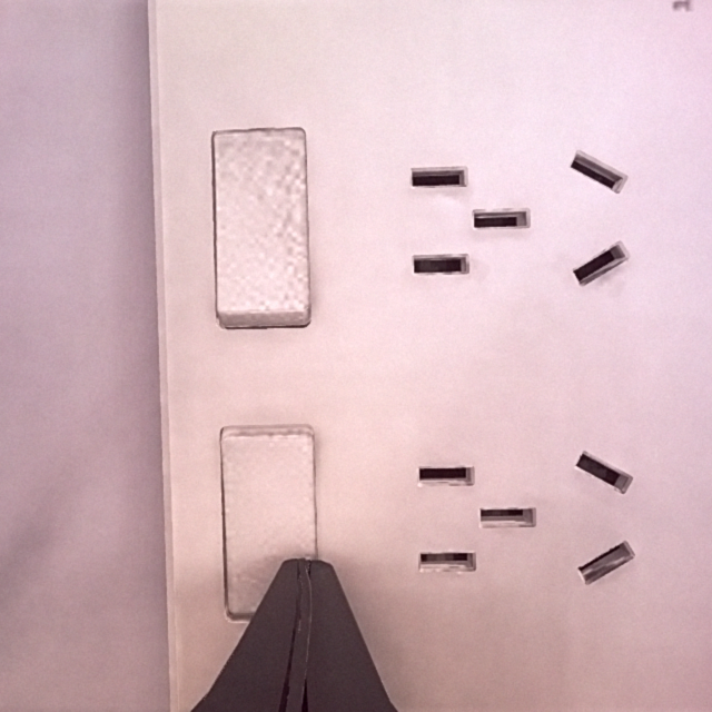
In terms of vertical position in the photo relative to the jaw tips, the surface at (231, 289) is further up.
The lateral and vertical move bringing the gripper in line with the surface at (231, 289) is 1 cm to the left and 4 cm up.
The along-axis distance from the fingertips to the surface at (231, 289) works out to 2 cm.
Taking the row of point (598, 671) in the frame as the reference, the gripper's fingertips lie above it.
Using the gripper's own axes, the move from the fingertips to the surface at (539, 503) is 4 cm to the right, 1 cm up and 1 cm forward.
